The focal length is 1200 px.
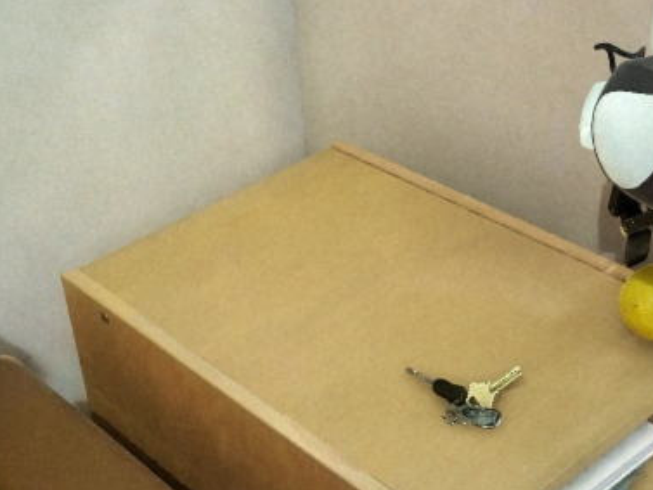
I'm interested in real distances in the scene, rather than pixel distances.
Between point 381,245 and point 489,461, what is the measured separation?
0.337m

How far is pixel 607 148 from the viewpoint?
776 millimetres

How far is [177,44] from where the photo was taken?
1461mm

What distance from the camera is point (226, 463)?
1.106m

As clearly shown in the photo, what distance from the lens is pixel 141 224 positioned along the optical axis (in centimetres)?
152.5

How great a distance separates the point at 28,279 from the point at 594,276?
0.674 m

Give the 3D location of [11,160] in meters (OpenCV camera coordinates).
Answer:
(-0.358, -0.096, 1.360)

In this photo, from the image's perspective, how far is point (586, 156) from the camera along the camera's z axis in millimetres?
1289

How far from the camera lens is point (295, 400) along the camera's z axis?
1.037 m

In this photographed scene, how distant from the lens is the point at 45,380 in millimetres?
1510

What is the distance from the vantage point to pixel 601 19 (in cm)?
120.0

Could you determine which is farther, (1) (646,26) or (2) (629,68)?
(1) (646,26)

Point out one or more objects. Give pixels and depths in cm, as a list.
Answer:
- keys (485, 418): 99.8 cm

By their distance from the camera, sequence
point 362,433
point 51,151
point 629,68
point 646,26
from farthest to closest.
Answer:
1. point 51,151
2. point 646,26
3. point 362,433
4. point 629,68

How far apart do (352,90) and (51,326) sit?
19.05 inches

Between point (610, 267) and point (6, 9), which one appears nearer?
point (610, 267)

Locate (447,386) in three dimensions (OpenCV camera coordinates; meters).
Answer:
(0.103, 0.121, 1.019)

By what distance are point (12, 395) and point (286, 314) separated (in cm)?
27.1
